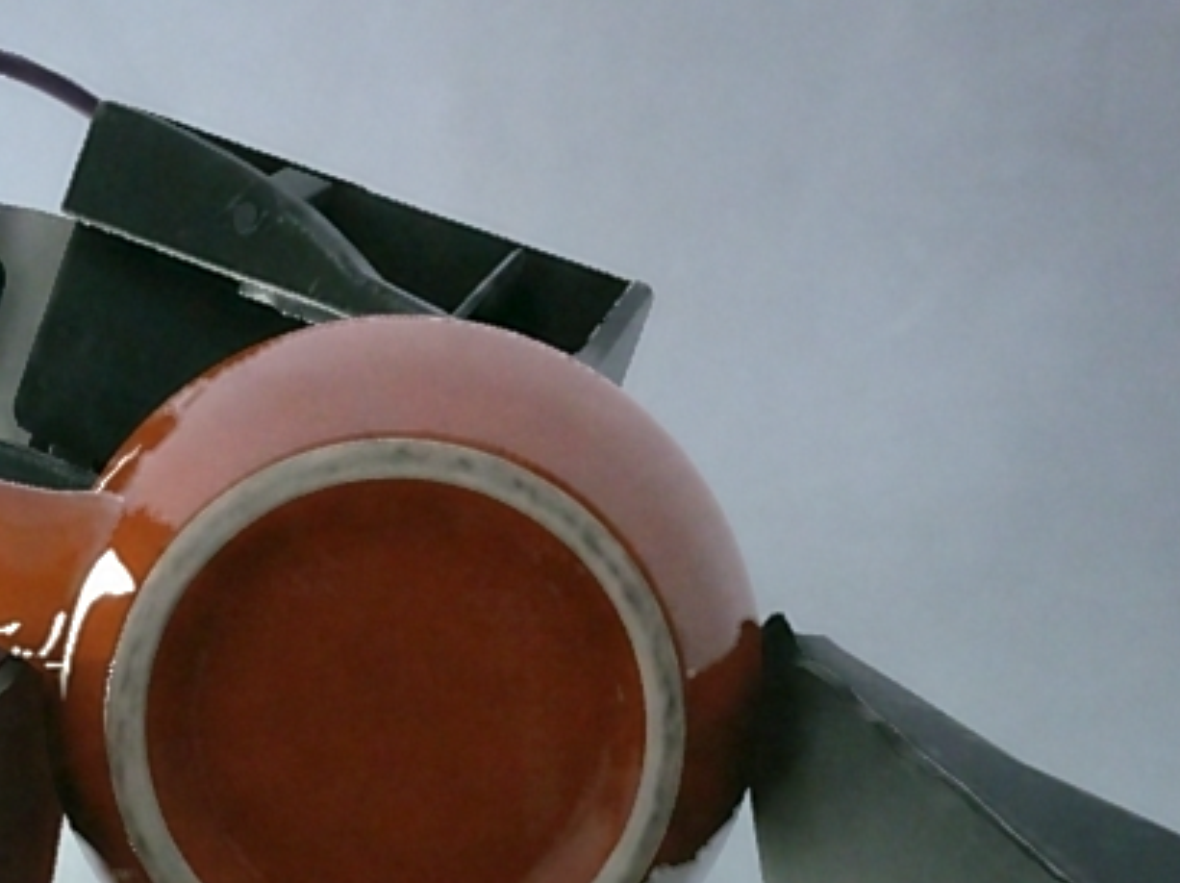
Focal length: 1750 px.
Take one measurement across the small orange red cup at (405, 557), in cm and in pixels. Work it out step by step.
Real size ≈ 5.4 cm
Opposite edges: (80, 848), (607, 378)
Size in the image = √((607 - 80)² + (848 - 378)²) = 706 px
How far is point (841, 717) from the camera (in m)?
0.123
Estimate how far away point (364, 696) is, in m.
0.117
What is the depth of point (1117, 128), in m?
0.691
